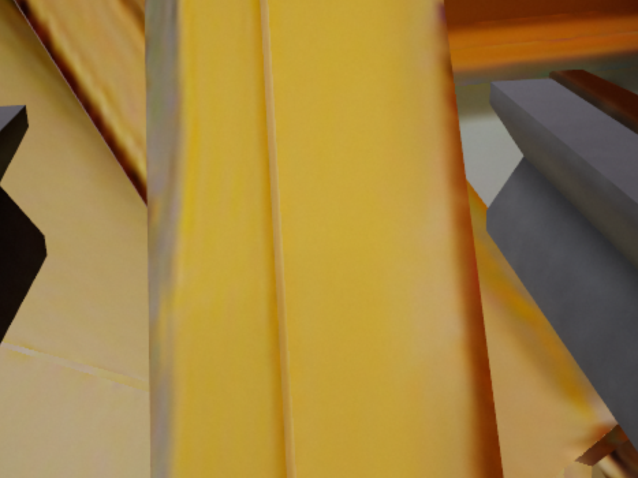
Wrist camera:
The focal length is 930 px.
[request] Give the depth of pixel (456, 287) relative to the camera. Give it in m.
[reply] Approx. 0.176m.
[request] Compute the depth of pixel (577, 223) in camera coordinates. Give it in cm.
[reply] Approx. 9.6cm.
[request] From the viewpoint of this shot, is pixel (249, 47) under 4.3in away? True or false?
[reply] False.
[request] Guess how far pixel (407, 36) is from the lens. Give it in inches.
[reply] Approx. 7.5in.
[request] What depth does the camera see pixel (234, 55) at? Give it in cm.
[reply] Approx. 20.1cm.
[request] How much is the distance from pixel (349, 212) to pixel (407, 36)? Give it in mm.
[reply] Approx. 40mm.
